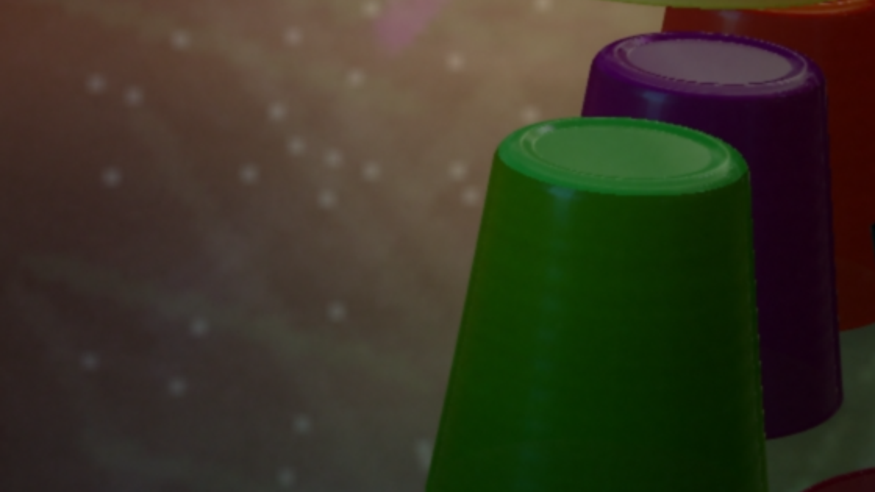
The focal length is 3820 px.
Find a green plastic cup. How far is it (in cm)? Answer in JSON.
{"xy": [638, 364], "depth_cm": 81.4}
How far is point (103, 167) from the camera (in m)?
1.07
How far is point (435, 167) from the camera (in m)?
1.09
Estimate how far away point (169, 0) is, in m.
1.25
